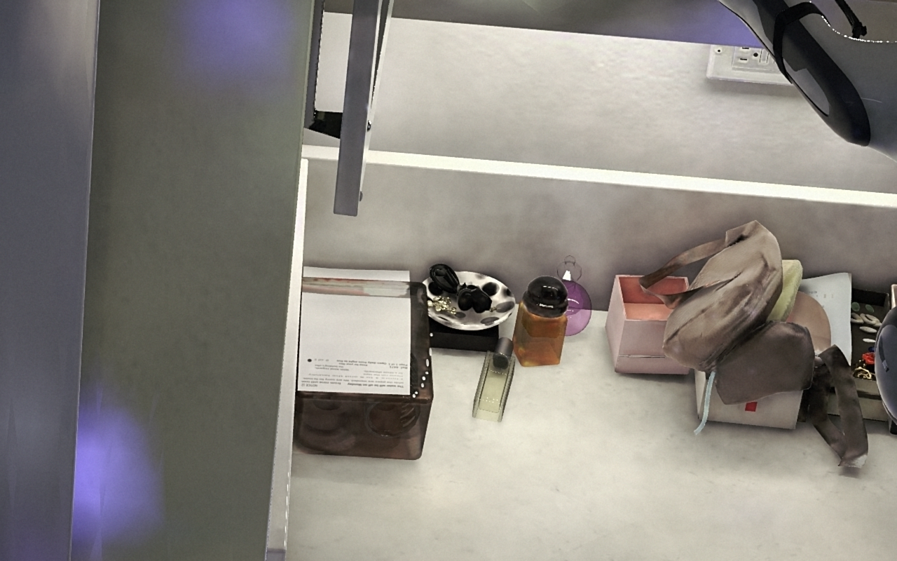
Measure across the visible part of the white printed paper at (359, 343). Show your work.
Physical size ≈ 10.6 cm
Opposite edges: (299, 341), (410, 345)
Size in the image = sqrt((410 - 299)^2 + (345 - 341)^2) = 111 px
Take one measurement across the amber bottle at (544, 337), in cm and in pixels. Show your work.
Physical size ≈ 5.3 cm
Opposite edges: (513, 331), (563, 341)
Size in the image = sqrt((563 - 513)^2 + (341 - 331)^2) = 51 px
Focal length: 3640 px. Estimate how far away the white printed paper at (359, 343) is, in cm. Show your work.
Depth = focal length * physical size / size in the image = 3640 * 10.6 / 111 = 347.6 cm
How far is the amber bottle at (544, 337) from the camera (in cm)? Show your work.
Depth = focal length * physical size / size in the image = 3640 * 5.3 / 51 = 378.3 cm
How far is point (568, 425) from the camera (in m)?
3.517
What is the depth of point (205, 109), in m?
2.729
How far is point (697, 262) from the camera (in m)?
3.656
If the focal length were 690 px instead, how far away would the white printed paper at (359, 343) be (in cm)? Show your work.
Depth = focal length * physical size / size in the image = 690 * 10.6 / 111 = 65.9 cm
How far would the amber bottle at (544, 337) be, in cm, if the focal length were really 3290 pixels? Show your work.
Depth = focal length * physical size / size in the image = 3290 * 5.3 / 51 = 341.9 cm
